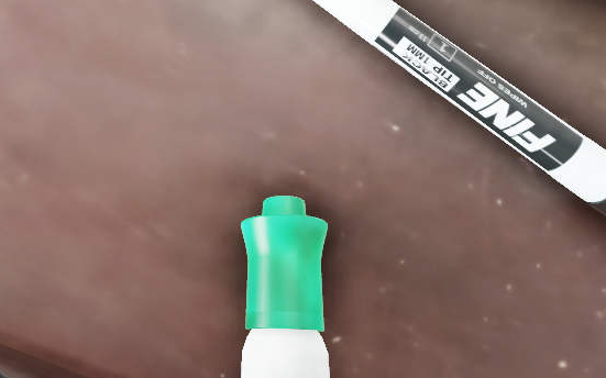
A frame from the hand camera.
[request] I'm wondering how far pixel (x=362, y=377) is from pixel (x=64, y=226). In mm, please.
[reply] 77 millimeters
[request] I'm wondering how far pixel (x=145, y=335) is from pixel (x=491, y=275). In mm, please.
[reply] 81 millimeters
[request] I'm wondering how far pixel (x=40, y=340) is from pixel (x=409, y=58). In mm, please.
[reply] 105 millimeters
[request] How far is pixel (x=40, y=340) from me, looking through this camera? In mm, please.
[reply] 108 millimeters
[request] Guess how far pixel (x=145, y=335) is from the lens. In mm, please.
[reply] 112 millimeters
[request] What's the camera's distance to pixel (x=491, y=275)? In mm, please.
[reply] 123 millimeters
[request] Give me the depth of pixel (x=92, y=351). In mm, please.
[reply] 110 millimeters
